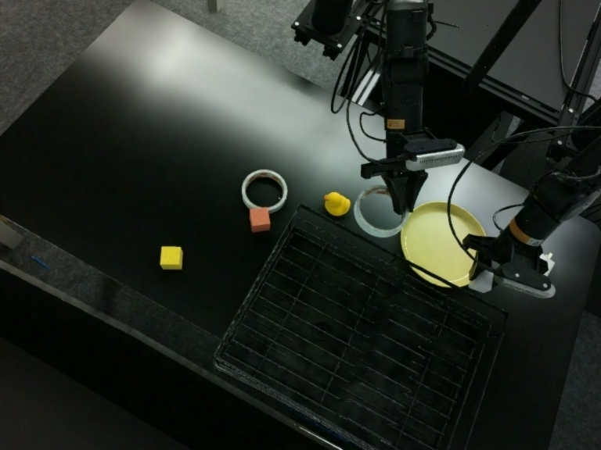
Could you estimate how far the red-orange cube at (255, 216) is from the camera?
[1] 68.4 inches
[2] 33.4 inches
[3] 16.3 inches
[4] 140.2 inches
[2] 33.4 inches
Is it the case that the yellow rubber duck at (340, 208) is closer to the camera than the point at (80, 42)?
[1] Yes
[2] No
[1] Yes
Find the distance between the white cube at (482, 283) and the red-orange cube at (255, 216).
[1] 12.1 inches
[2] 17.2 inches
[2] 17.2 inches
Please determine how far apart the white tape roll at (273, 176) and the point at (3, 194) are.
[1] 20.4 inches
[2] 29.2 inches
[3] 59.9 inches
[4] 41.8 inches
[1] 20.4 inches
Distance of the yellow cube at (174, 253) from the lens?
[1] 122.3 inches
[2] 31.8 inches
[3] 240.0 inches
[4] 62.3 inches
[2] 31.8 inches
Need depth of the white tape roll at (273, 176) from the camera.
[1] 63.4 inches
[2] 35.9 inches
[2] 35.9 inches
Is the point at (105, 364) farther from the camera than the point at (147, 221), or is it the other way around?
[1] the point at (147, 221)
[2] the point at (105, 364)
[2] the point at (105, 364)
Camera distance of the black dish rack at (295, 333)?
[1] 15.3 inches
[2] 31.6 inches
[2] 31.6 inches
